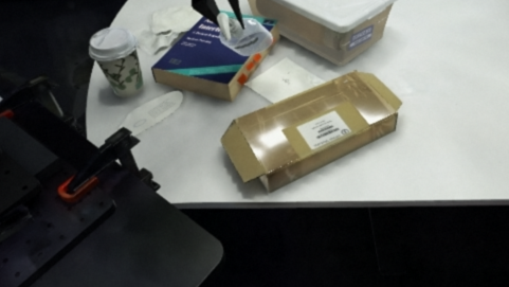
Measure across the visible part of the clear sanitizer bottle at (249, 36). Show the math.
Physical span ≈ 6.9 cm
Edge pixels: (230, 48), (264, 27)
Span in pixels = √((264 - 230)² + (48 - 27)²) = 40 px
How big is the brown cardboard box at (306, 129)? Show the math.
Physical span ≈ 30.9 cm
Edge pixels: (233, 164), (390, 90)
Span in pixels = √((390 - 233)² + (164 - 90)²) = 174 px
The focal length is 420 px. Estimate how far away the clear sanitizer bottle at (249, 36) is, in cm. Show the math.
Depth = focal length × physical span / span in pixels = 420 × 6.9 / 40 = 72.5 cm
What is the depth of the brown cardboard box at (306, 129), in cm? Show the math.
Depth = focal length × physical span / span in pixels = 420 × 30.9 / 174 = 74.6 cm
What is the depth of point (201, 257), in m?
0.46
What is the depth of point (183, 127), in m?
0.80
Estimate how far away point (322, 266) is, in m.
1.32
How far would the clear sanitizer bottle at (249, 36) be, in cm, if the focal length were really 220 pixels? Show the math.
Depth = focal length × physical span / span in pixels = 220 × 6.9 / 40 = 38.0 cm
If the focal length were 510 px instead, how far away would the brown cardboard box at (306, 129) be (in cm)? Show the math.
Depth = focal length × physical span / span in pixels = 510 × 30.9 / 174 = 90.6 cm
